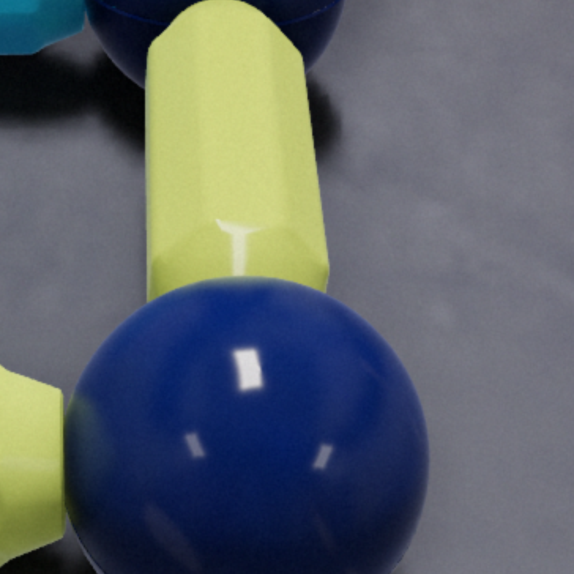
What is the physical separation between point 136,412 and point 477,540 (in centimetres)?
5.1

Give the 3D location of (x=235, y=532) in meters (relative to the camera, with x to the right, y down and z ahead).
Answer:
(-0.004, 0.021, 0.140)

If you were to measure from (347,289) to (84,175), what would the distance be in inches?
1.42

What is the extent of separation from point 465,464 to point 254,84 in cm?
4.8

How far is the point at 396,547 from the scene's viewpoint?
149 millimetres

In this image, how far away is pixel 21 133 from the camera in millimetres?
216

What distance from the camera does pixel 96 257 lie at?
0.659 feet

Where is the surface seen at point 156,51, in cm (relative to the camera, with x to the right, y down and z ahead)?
(-1.5, -2.7, 19.6)

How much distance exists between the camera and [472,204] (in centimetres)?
22.4

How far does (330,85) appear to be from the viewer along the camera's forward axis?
238 mm

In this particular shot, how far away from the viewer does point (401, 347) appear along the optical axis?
19.9 cm

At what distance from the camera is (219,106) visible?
18.2cm

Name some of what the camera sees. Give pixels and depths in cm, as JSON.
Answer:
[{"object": "dark blue ball", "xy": [219, 465], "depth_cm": 14.0}]

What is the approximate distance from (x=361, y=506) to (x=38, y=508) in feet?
0.094

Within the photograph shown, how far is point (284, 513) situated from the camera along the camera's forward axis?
140 mm
